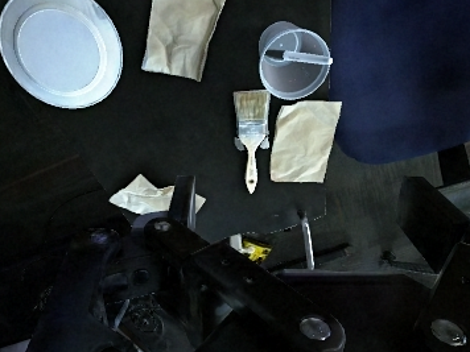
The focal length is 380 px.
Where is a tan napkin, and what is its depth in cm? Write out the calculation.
Pixel: (176, 30)
Edges: (149, 23), (212, 36)
Span in the image = √((212 − 149)² + (36 − 23)²) = 64 px
Physical span ≈ 9.7 cm
Depth = focal length × physical span / span in the image = 380 × 9.7 / 64 = 57.6 cm
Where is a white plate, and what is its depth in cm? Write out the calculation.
Pixel: (33, 27)
Edges: (0, 50), (122, 50)
Span in the image = 122 − 0 = 122 px
Physical span ≈ 19.1 cm
Depth = focal length × physical span / span in the image = 380 × 19.1 / 122 = 59.5 cm
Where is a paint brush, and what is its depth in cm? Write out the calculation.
Pixel: (247, 112)
Edges: (235, 141), (267, 141)
Span in the image = 267 − 235 = 32 px
Physical span ≈ 5.7 cm
Depth = focal length × physical span / span in the image = 380 × 5.7 / 32 = 67.7 cm
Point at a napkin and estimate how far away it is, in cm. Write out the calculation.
Pixel: (289, 158)
Edges: (274, 136), (331, 145)
Span in the image = √((331 − 274)² + (145 − 136)²) = 58 px
Physical span ≈ 10.5 cm
Depth = focal length × physical span / span in the image = 380 × 10.5 / 58 = 68.8 cm
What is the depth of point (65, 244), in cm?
176.9
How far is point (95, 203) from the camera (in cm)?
166.9
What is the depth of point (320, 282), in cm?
9.8
